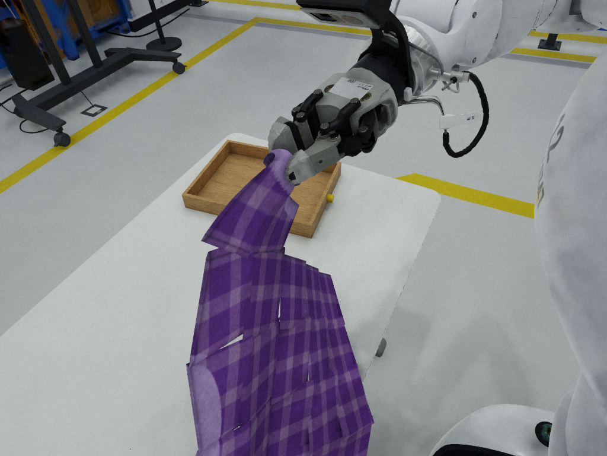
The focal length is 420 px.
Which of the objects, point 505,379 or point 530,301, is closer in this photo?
point 505,379

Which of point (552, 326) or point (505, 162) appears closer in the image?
point (552, 326)

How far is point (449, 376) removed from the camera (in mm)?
1306

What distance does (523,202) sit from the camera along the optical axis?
183.0 centimetres

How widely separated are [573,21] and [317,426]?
640mm

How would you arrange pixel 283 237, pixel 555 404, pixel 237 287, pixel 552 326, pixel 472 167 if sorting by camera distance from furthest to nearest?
1. pixel 472 167
2. pixel 552 326
3. pixel 555 404
4. pixel 283 237
5. pixel 237 287

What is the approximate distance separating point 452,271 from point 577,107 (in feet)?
4.696

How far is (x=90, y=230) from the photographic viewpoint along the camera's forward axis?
188.4cm

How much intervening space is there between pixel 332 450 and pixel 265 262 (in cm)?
32.3

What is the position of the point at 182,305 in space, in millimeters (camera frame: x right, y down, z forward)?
(-222, 143, 778)

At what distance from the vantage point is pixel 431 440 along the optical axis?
46.45 inches

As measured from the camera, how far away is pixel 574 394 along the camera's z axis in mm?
412

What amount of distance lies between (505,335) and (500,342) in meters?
0.036

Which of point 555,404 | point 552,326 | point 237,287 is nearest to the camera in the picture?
point 237,287

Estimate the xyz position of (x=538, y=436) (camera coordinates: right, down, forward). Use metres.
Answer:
(0.453, 0.402, 0.813)

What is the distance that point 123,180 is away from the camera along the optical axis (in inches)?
83.91

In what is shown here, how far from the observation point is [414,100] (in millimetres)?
401

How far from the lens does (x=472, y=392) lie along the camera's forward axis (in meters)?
1.266

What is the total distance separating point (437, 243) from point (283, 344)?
4.412ft

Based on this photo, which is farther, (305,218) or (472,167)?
(472,167)

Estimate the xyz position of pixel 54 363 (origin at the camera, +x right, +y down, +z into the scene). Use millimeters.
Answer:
(-413, 224, 701)

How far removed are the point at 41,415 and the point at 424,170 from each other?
179.1cm

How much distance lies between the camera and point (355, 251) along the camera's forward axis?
2.837 ft
